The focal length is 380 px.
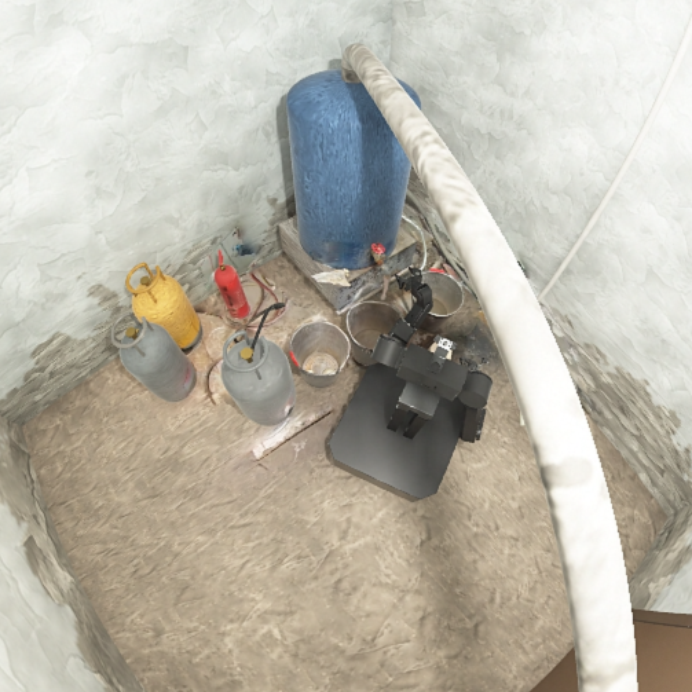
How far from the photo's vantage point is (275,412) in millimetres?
1956

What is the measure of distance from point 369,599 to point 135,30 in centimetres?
287.2

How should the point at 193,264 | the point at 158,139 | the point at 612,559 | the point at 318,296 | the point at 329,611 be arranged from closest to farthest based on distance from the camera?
the point at 612,559
the point at 158,139
the point at 329,611
the point at 193,264
the point at 318,296

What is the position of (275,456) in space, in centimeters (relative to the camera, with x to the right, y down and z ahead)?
(-39.4, 62.9, 208.9)

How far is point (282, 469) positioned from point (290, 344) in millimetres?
708

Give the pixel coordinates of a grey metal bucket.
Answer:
[326,337]

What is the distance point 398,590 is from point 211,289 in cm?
224.0

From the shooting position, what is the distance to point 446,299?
2454 millimetres

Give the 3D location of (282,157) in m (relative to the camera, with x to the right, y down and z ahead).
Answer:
(-0.366, -1.118, 2.054)

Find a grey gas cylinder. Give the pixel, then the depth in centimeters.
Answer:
(266, 370), 171.6 centimeters

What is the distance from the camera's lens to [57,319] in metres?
1.744

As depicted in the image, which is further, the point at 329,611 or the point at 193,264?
the point at 193,264

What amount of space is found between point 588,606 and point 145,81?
2.089m

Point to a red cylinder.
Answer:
(240,306)

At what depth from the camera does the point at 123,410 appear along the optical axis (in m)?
2.157

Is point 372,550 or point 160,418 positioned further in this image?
point 160,418

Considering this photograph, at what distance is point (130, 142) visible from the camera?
1361 mm

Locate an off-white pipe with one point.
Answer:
(589, 227)

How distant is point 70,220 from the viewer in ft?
4.663

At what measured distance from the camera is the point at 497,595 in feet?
5.678

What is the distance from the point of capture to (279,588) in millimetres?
1746
